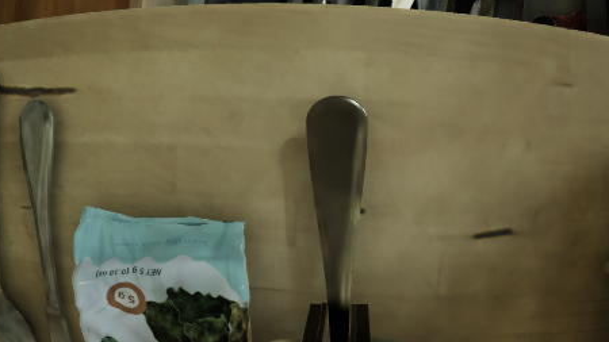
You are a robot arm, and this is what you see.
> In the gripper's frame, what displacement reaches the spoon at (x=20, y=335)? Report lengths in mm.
left 193, down 39, forward 28
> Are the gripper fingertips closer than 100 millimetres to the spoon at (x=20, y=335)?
No.
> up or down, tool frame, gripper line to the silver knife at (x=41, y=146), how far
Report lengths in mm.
up 72
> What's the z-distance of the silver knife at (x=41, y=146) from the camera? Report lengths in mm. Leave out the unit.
198
